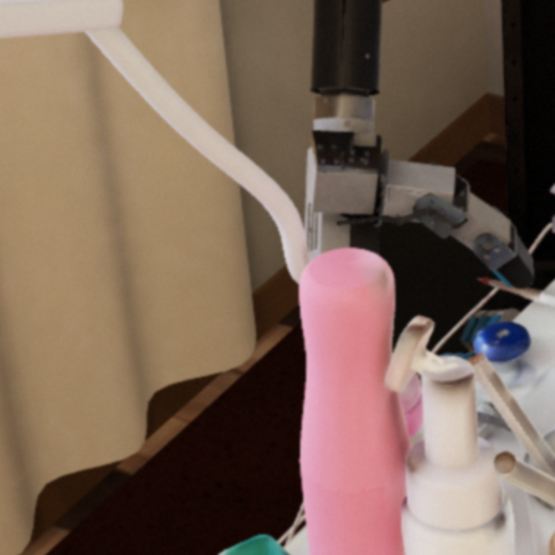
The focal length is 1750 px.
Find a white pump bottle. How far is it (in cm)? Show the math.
Position in the image: (463, 488)
Edges: (405, 495), (501, 483)
Span in the image = √((501 − 405)² + (495 − 483)²) = 97 px
Real span ≈ 4.5 cm
Distance = focal length × real span ÷ span in the image = 1750 × 4.5 ÷ 97 = 81.2 cm
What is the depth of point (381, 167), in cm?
108.1
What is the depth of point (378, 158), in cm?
109.0
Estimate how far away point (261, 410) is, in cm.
226.2
